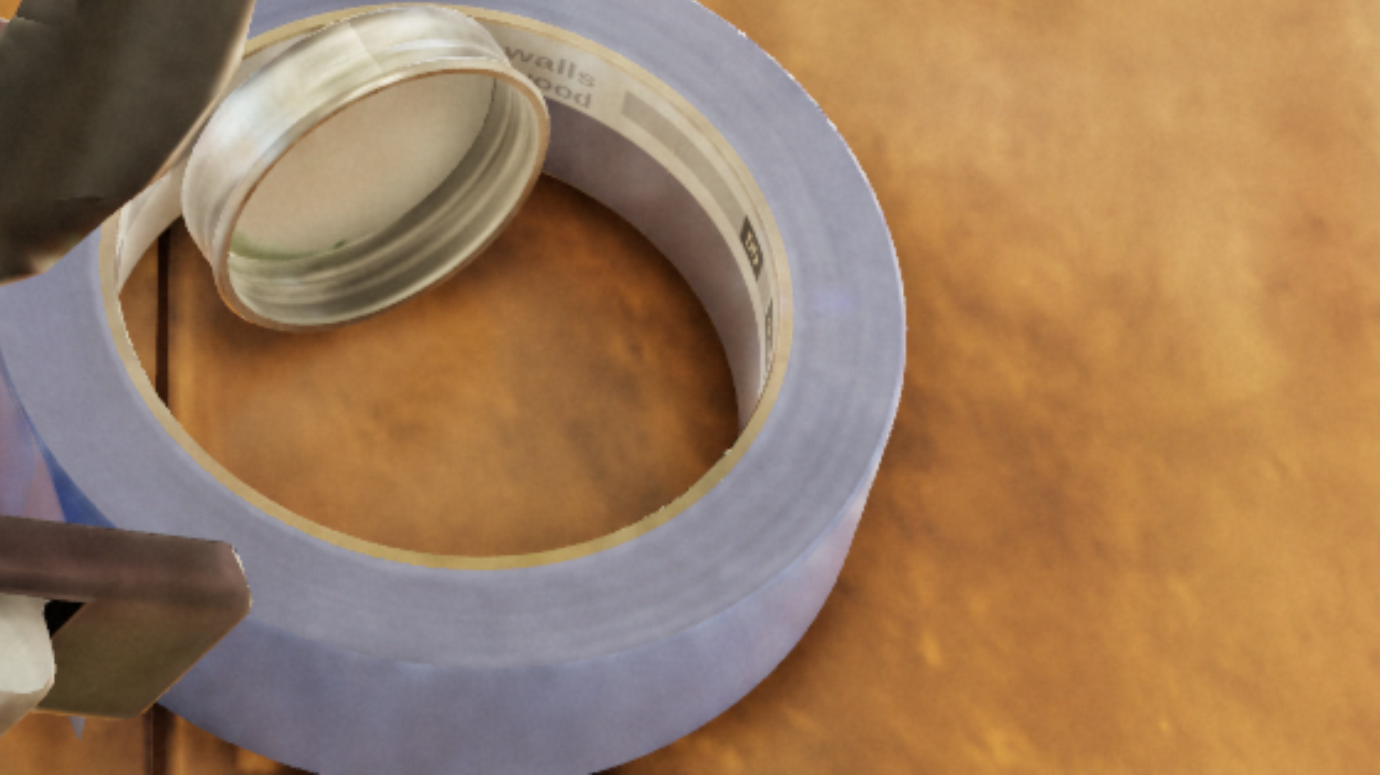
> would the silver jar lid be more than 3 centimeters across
Yes
